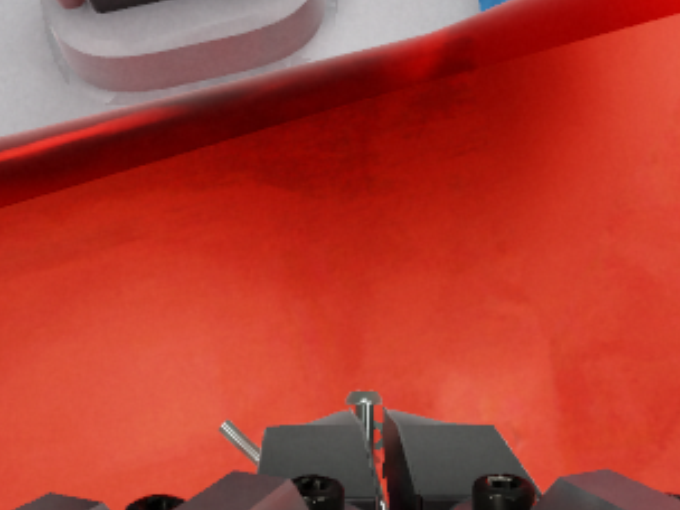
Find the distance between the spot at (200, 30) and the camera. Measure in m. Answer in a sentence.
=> Seen from the camera, the spot at (200, 30) lies at a depth of 0.67 m.
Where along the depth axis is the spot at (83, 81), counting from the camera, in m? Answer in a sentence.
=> The spot at (83, 81) lies at roughly 0.72 m from the camera.
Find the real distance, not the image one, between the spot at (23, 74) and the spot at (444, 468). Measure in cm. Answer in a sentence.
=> The spot at (444, 468) lies at a distance from the spot at (23, 74) of about 74 cm.
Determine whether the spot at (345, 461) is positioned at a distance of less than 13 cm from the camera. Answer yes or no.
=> Yes.
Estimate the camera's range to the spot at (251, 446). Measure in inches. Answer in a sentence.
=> The spot at (251, 446) sits 7 in from the camera.
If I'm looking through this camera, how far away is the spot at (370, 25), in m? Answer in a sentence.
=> In camera coordinates, the spot at (370, 25) has a depth of 0.75 m.
